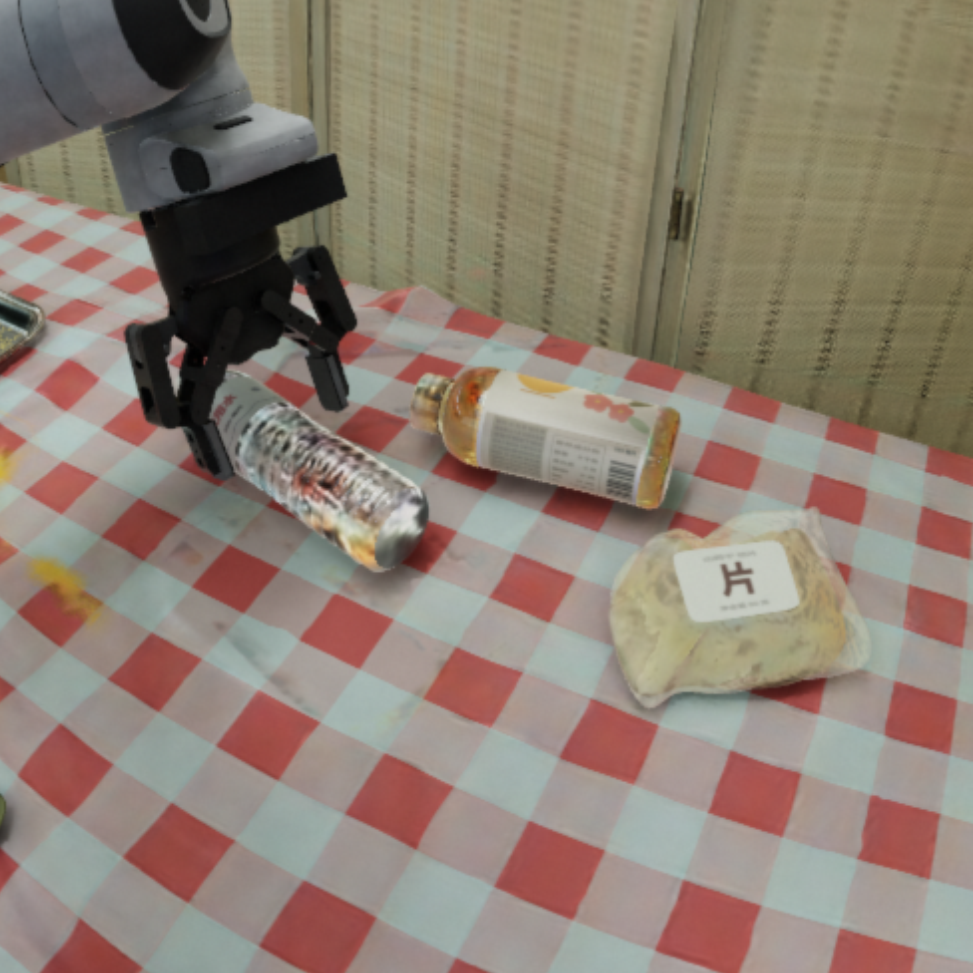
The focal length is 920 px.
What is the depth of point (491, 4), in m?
0.727
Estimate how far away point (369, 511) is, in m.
0.490
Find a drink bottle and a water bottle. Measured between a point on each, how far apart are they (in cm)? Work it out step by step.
Drink bottle: pixel (475, 407), depth ≈ 56.5 cm
Water bottle: pixel (314, 485), depth ≈ 50.6 cm
Gap across the image ≈ 9.7 cm
Depth gap = 56.5 - 50.6 = 5.9 cm
Distance = √(gap across the image² + depth gap²) = √(9.7² + 5.9²) = 11.4 cm
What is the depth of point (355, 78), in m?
0.883
